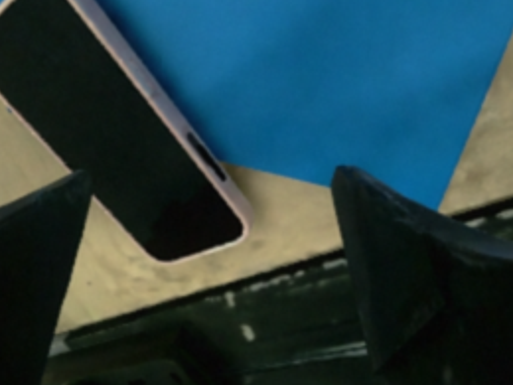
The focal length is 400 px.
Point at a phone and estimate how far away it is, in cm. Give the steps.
Position in the image: (68, 68)
Edge pixels: (4, 1), (230, 246)
Size in pixels = √((230 - 4)² + (246 - 1)²) = 333 px
True size ≈ 15.1 cm
Depth = focal length × true size / size in pixels = 400 × 15.1 / 333 = 18.1 cm
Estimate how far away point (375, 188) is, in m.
0.121
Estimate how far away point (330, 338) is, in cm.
23.8
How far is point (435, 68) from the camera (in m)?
0.155
